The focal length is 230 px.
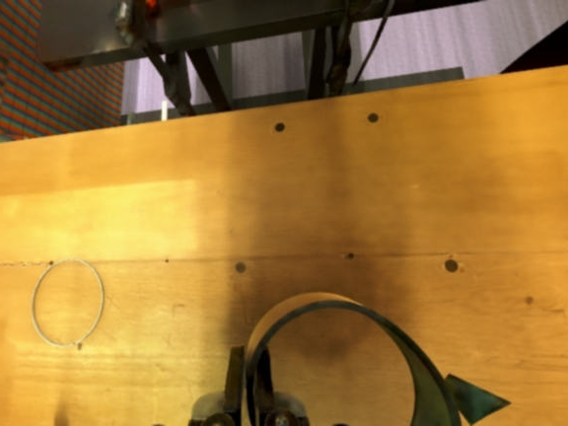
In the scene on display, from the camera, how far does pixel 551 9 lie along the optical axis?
122.2 centimetres

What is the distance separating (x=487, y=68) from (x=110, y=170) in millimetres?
1544

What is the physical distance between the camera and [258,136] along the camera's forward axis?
8.36 inches

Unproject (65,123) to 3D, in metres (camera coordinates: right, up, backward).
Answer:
(-0.822, 0.332, -0.716)

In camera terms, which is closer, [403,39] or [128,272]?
[128,272]

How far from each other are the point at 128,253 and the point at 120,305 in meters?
0.047

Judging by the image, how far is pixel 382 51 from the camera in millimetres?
1206

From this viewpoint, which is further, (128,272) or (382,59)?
(382,59)

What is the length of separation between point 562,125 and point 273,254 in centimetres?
23.8

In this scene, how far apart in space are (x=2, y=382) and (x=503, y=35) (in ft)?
6.084

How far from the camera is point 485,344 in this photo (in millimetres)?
184

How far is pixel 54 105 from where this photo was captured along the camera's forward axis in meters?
0.679

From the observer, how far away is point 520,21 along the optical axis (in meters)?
1.216

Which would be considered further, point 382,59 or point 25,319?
point 382,59

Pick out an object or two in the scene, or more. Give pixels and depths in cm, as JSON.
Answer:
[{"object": "ring", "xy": [428, 382], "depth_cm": 10.7}]

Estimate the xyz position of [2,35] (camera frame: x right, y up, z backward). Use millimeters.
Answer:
(-839, 529, -537)

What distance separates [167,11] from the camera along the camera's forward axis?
25.9 centimetres

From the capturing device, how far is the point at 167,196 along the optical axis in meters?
0.203
